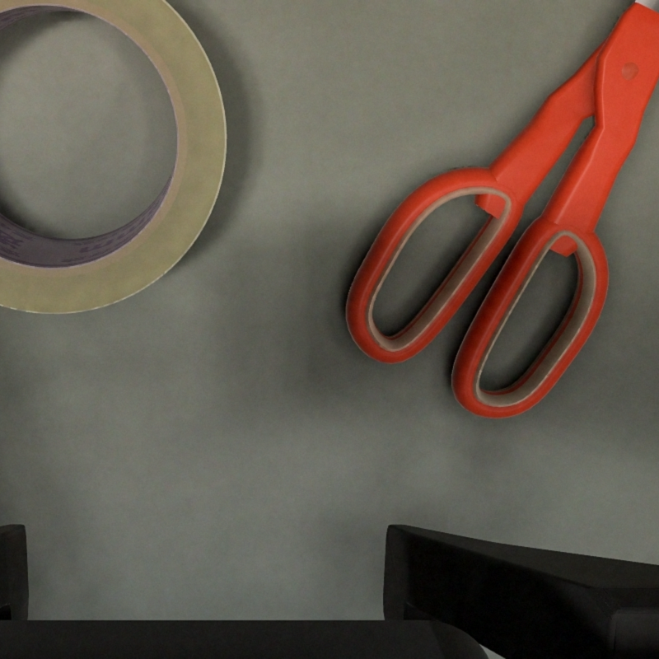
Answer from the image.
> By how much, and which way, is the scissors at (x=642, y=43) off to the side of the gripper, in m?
right: 0.142
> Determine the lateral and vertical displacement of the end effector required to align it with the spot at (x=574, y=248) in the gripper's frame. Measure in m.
right: 0.127, up: 0.010
